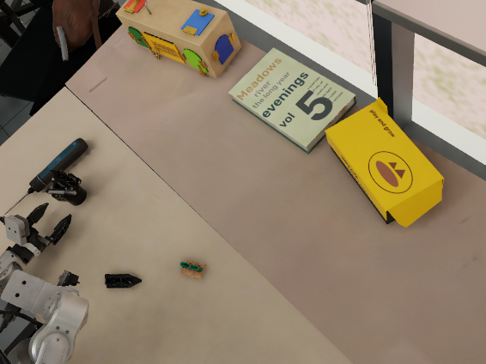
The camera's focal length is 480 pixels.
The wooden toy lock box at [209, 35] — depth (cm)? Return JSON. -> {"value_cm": 113.0}
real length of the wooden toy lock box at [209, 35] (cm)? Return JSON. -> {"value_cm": 33.2}
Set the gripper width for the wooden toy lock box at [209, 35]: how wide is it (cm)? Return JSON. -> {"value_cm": 16.7}
